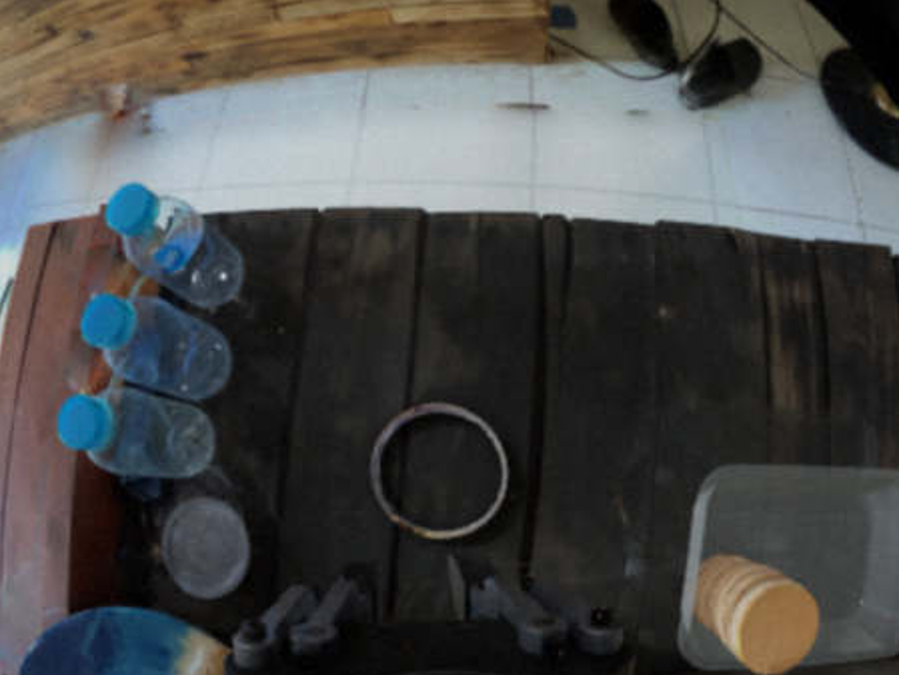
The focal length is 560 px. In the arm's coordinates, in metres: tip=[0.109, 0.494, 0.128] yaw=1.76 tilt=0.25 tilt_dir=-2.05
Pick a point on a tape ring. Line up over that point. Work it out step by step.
Tape ring: at (455, 533)
Where the gripper would land: (445, 534)
Error right in the picture ~ 0.006 m
Error up in the picture ~ 0.001 m
Picture right, in the arm's axes = (cos(yaw), sin(yaw)) = (cos(1.76), sin(1.76)) = (-0.188, 0.982)
Picture up, in the arm's axes = (-sin(yaw), cos(yaw)) = (-0.982, -0.188)
Move = error right * picture right + error up * picture up = 0.006 * (-0.188, 0.982) + 0.001 * (-0.982, -0.188) = (-0.002, 0.006) m
Goal = tip + move = (0.109, 0.494) + (-0.002, 0.006) = (0.107, 0.500) m
Distance to move = sqrt((-0.002)**2 + 0.006**2) = 0.006 m
Lined up before the move (within 0.02 m)? 0.006 < 0.02, so yes
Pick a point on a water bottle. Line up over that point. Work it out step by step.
Water bottle: at (139, 327)
Where the gripper would land: (445, 534)
Error right in the picture ~ -0.161 m
Error up in the picture ~ 0.119 m
Picture right, in the arm's axes = (cos(yaw), sin(yaw)) = (cos(1.76), sin(1.76)) = (-0.188, 0.982)
Picture up, in the arm's axes = (-sin(yaw), cos(yaw)) = (-0.982, -0.188)
Move = error right * picture right + error up * picture up = -0.161 * (-0.188, 0.982) + 0.119 * (-0.982, -0.188) = (-0.087, -0.180) m
Goal = tip + move = (0.109, 0.494) + (-0.087, -0.180) = (0.022, 0.314) m
Distance to move = sqrt((-0.087)**2 + (-0.180)**2) = 0.200 m
Lined up before the move (within 0.02 m)? 0.200 >= 0.02, so no
